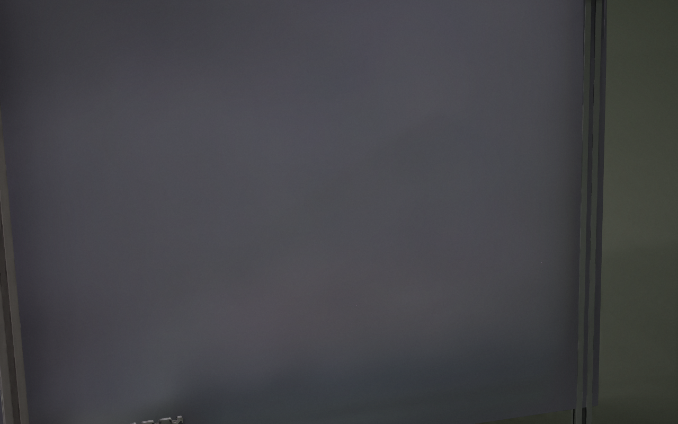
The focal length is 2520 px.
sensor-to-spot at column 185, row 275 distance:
13.9 ft
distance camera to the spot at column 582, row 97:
14.0 ft
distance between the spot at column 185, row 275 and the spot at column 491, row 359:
1.9 ft
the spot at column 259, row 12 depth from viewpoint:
13.3 ft
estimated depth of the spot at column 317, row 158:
13.8 ft
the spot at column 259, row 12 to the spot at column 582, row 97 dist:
2.0 ft
